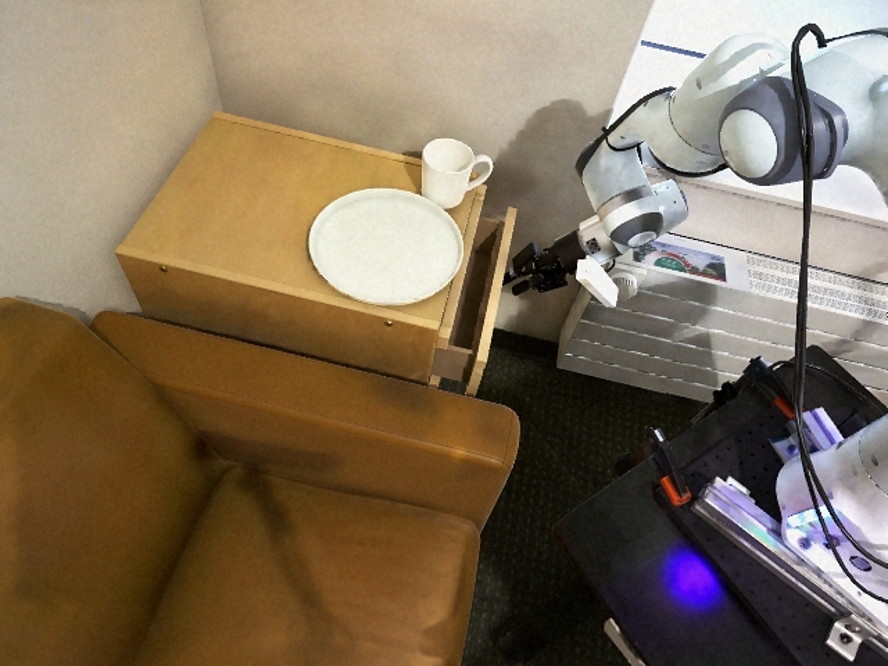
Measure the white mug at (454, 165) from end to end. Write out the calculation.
True span ≈ 11.7 cm
Opposite edges: (434, 202), (466, 144)
Apparent span = √((466 − 434)² + (202 − 144)²) = 66 px
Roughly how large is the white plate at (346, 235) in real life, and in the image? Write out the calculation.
True span ≈ 26.4 cm
Opposite edges: (309, 246), (463, 246)
Apparent span = 463 − 309 = 154 px
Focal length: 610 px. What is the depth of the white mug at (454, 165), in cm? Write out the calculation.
Depth = focal length × true span / apparent span = 610 × 11.7 / 66 = 108.1 cm
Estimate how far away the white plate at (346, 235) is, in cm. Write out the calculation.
Depth = focal length × true span / apparent span = 610 × 26.4 / 154 = 104.6 cm
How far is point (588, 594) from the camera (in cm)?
140.6
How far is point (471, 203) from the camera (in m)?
1.153
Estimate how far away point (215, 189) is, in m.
1.094
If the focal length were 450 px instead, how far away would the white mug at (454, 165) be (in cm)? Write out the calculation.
Depth = focal length × true span / apparent span = 450 × 11.7 / 66 = 79.8 cm
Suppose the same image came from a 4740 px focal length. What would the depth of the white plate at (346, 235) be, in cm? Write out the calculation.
Depth = focal length × true span / apparent span = 4740 × 26.4 / 154 = 812.6 cm
